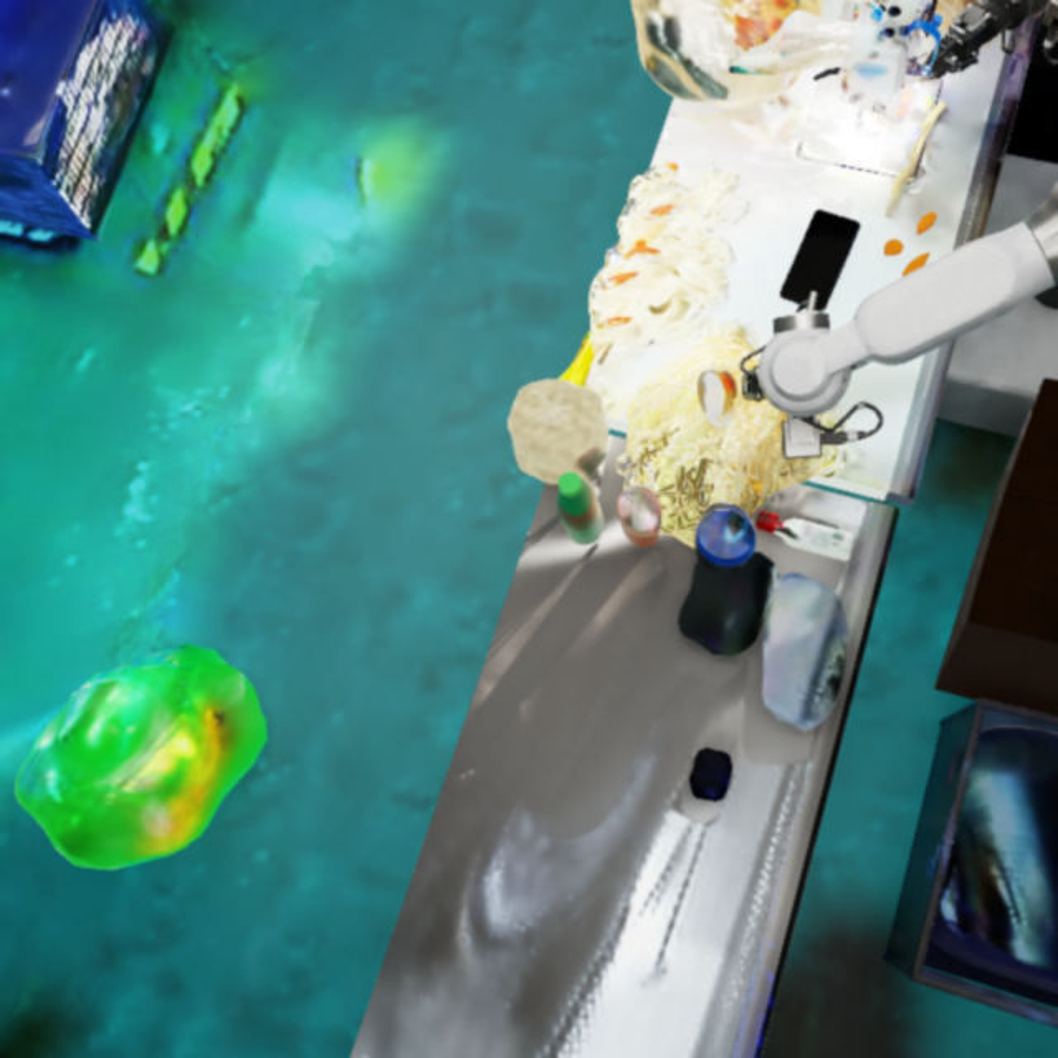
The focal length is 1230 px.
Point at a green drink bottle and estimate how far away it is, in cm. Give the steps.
Location: (586, 528)
Edges: (558, 514), (598, 502)
Size in pixels = sqrt((598 - 558)^2 + (514 - 502)^2) = 42 px
Actual size ≈ 5.5 cm
Distance from the camera = focal length * actual size / size in pixels = 1230 * 5.5 / 42 = 161.1 cm
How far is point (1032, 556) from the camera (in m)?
1.84
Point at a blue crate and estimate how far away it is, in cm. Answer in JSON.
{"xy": [919, 918], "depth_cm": 196.7}
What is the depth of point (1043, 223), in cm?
116.2
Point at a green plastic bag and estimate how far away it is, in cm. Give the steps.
Location: (161, 710)
Edges: (60, 852), (226, 661)
Size in pixels = sqrt((226 - 60)^2 + (852 - 661)^2) = 253 px
Actual size ≈ 46.3 cm
Distance from the camera = focal length * actual size / size in pixels = 1230 * 46.3 / 253 = 225.1 cm
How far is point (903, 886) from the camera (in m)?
2.22
